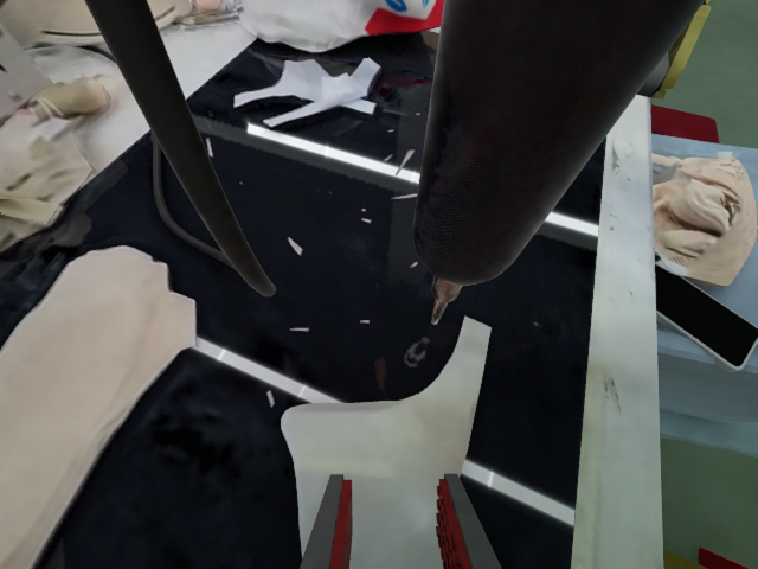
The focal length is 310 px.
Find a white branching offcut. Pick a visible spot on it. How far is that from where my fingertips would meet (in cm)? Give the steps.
Where the fingertips would meet: at (394, 510), depth ~ 10.8 cm
White branching offcut: at (325, 97), depth ~ 30.4 cm
Forward = object depth - fingertip depth = 30.4 - 10.8 = 19.6 cm
Right of the fingertips ~ -5.8 cm
Down from the fingertips ~ -26.3 cm
Straight-line distance = sqrt(forward**2 + right**2 + down**2) = sqrt(19.6**2 + (-5.8)**2 + (-26.3)**2) = 33.3 cm
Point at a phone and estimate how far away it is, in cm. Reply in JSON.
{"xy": [706, 317], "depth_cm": 34.7}
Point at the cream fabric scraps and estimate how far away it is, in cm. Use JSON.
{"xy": [30, 198], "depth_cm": 24.0}
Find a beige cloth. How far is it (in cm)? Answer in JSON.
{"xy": [694, 235], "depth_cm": 36.9}
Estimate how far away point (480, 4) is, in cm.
4.6
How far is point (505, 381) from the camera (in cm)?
19.1
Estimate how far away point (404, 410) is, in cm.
17.9
